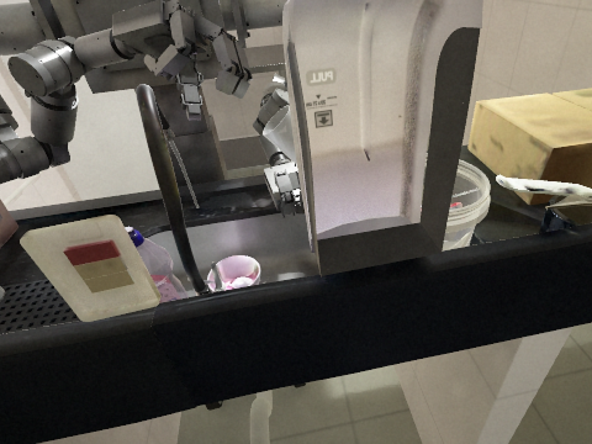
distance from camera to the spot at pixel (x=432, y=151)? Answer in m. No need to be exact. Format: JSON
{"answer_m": 0.38}

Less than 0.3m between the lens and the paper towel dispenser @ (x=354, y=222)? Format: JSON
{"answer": false}

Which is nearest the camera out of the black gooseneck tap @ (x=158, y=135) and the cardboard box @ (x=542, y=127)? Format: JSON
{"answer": "black gooseneck tap"}

